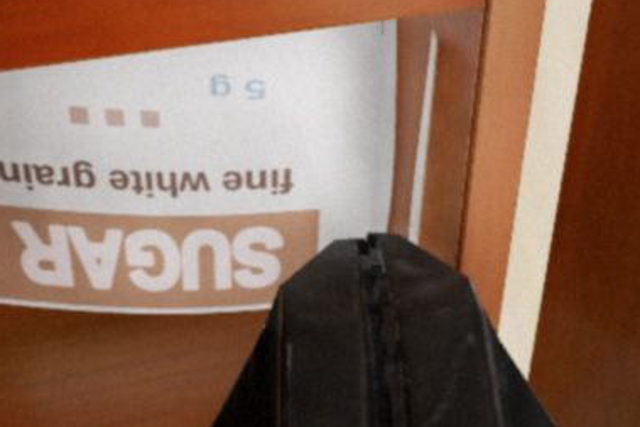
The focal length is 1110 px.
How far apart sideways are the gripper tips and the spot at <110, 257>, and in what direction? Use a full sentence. Measured sideways from the fingers, the position of the spot at <110, 257> is 3.0cm to the left.
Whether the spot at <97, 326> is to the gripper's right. No
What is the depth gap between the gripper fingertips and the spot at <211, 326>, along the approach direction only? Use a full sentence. Along where the gripper points, the separation between its tips and the spot at <211, 326> is 1.7cm.
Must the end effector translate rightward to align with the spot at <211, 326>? No
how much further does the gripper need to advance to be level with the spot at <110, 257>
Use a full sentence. Projected onto the approach axis, the distance from the fingertips to the spot at <110, 257> comes to 0.8cm.
